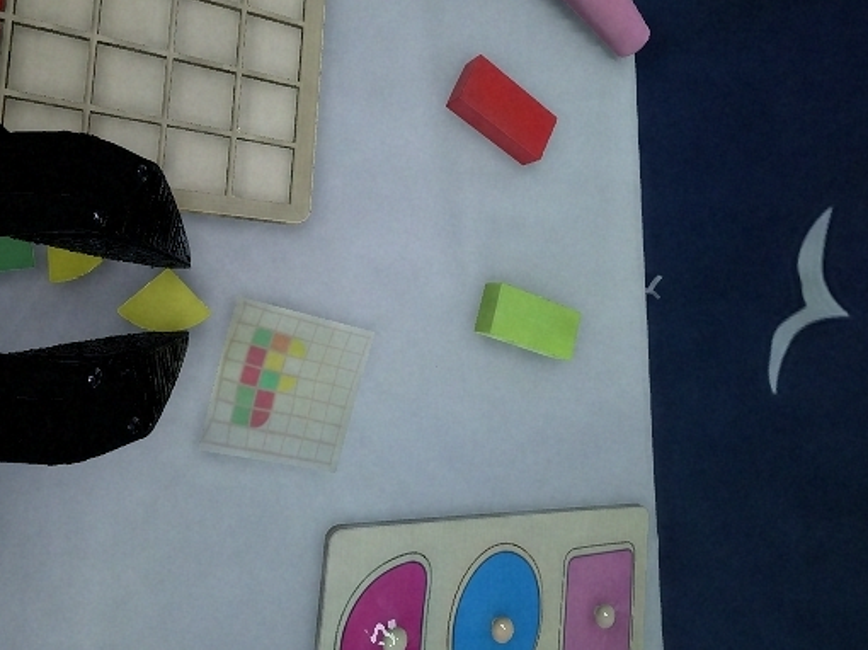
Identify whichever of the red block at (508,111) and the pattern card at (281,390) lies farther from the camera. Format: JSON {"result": "red block"}
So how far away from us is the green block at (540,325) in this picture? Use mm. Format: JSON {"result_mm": 284}
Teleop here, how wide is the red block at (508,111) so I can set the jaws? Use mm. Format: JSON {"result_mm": 32}
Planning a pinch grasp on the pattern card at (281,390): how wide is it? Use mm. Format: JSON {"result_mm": 68}
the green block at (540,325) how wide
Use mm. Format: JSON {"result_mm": 29}
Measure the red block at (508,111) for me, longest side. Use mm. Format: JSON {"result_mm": 62}
